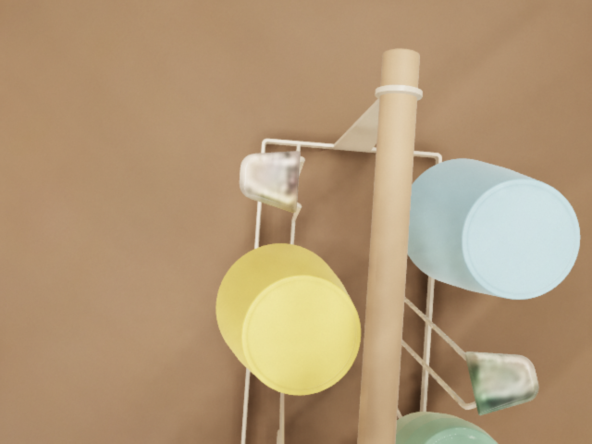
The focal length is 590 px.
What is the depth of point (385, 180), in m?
0.22
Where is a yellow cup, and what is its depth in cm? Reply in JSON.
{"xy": [280, 285], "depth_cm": 25.6}
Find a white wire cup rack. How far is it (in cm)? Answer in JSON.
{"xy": [281, 171], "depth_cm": 26.8}
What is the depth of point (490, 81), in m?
0.42
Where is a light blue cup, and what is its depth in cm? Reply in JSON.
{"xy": [460, 215], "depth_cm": 26.4}
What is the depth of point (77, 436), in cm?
41.2
